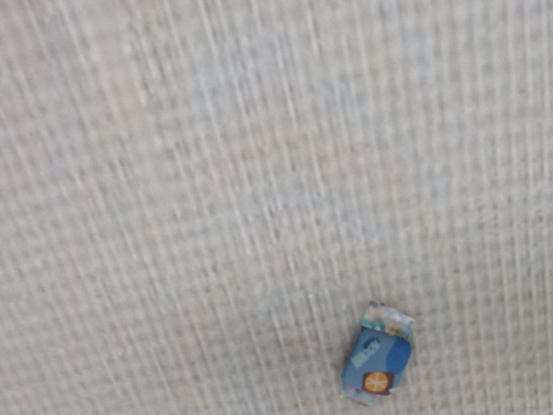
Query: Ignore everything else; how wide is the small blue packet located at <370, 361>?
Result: Somewhere near 3.4 cm.
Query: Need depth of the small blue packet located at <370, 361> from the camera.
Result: Roughly 20.4 cm.
